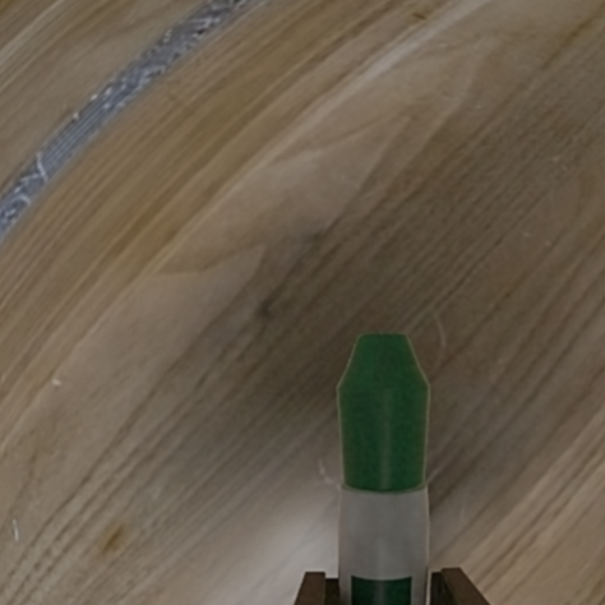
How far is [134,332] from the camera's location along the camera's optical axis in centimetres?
15.9

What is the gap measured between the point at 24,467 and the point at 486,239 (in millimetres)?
193

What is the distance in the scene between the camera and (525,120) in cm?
15.8

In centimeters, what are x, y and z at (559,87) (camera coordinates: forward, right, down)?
(15.9, 10.3, -9.1)

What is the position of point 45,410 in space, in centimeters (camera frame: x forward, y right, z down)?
(15.8, -9.9, 3.9)

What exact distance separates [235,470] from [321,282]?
0.223 feet

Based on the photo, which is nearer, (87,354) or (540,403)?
(540,403)

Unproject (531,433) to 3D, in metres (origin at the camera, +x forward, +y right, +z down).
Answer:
(0.138, 0.075, 0.042)

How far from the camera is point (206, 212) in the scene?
0.164 meters

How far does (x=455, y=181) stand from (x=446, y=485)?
0.340 feet

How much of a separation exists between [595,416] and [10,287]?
0.228m

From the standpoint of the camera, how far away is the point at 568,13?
0.545 feet

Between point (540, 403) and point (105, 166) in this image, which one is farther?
point (105, 166)

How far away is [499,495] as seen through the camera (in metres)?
0.135

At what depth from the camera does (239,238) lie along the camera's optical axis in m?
0.161

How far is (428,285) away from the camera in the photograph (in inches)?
5.93

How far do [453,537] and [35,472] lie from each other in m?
0.156

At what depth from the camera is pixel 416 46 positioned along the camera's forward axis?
16.8 centimetres

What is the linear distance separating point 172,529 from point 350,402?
0.335 ft

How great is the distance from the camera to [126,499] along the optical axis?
14.9 cm

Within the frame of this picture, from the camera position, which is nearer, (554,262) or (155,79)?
(554,262)
